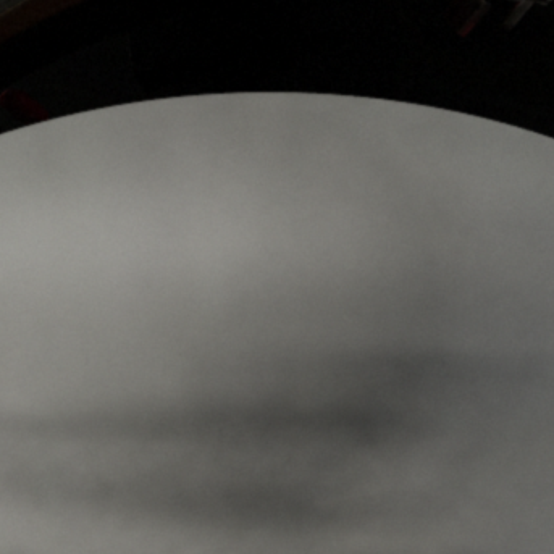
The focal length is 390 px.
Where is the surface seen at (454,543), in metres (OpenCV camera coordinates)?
(0.085, 0.120, 0.137)

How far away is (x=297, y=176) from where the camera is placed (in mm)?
149

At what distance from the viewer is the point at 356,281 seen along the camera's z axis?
14.6cm

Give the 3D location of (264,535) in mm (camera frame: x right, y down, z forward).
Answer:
(-6, 109, 139)

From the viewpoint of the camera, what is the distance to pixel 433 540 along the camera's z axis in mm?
138

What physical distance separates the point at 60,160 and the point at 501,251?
0.19 meters

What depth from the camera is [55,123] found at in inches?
6.02

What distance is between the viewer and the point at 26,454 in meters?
0.14

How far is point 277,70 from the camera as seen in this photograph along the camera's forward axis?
43.1cm

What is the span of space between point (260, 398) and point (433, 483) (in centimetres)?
8.4

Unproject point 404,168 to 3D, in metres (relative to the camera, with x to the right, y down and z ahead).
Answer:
(0.050, -0.045, 0.149)

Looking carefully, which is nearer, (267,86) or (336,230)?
(336,230)

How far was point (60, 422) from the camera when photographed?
14.4cm

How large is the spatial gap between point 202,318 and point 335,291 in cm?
5.1

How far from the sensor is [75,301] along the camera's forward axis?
14.7cm

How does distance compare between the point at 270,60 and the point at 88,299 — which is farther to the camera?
the point at 270,60

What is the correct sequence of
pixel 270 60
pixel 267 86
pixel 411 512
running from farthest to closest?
pixel 267 86 > pixel 270 60 > pixel 411 512

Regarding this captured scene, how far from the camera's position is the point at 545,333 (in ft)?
0.47

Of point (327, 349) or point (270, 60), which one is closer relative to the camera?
point (327, 349)

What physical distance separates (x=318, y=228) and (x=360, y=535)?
0.429 feet

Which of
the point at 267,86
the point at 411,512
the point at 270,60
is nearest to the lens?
the point at 411,512

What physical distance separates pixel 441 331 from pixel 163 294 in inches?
4.32

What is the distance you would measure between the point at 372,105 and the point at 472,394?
12.7 cm
